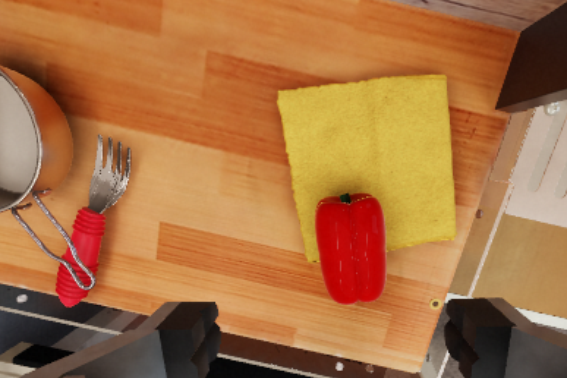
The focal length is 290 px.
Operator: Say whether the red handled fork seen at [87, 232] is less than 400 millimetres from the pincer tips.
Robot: yes
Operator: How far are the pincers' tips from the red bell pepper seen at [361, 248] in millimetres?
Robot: around 81 millimetres
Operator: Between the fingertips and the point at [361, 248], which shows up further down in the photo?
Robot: the fingertips
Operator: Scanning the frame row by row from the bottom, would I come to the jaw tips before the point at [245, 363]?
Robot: no
